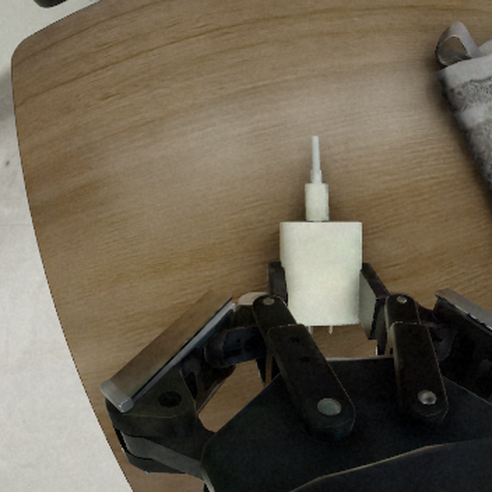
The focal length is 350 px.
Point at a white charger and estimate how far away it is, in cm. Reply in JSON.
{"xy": [331, 280], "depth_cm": 15.6}
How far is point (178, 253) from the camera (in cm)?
18.8
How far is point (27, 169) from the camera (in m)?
0.187
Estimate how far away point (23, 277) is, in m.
0.921
